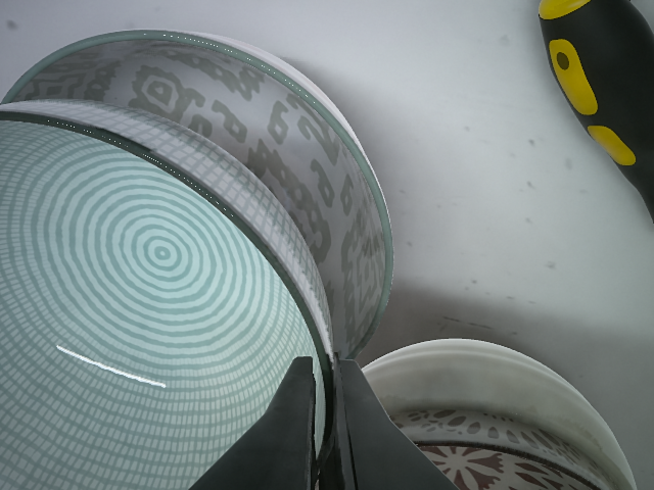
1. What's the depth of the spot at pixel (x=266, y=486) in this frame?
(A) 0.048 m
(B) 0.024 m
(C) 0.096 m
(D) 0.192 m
C
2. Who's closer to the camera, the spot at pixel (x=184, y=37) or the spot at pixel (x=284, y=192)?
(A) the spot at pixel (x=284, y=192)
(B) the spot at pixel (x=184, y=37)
B
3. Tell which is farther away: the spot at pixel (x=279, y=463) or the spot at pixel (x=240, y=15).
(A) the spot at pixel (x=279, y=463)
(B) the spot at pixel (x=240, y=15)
B
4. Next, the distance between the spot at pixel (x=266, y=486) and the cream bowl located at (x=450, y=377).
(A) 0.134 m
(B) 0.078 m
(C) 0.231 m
A
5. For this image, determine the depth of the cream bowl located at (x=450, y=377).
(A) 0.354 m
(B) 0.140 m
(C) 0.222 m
C
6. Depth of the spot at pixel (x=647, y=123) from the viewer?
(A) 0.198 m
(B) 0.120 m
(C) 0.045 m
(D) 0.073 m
A
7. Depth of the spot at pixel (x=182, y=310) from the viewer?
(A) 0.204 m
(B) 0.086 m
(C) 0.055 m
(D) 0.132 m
A
